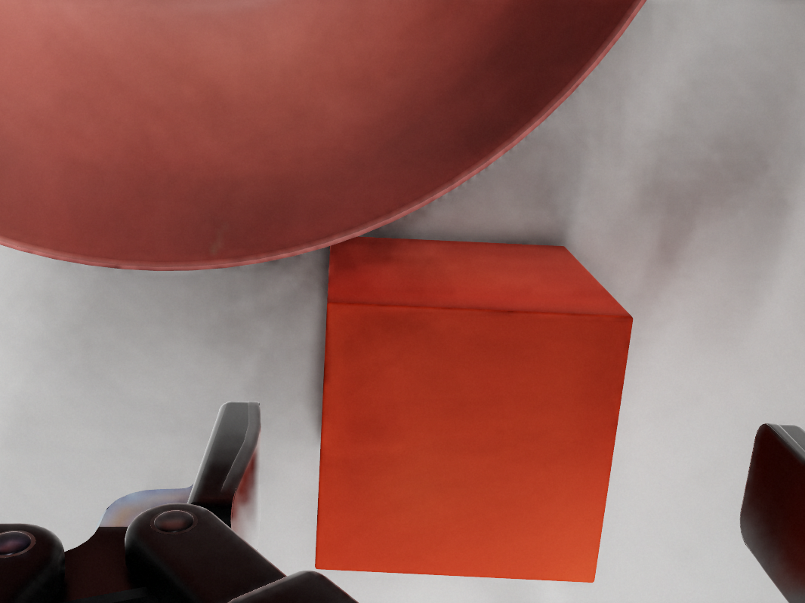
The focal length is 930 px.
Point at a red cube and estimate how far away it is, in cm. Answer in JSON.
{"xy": [424, 451], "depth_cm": 17.2}
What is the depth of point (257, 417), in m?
0.148
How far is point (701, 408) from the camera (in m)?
0.226
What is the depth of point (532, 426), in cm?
17.0
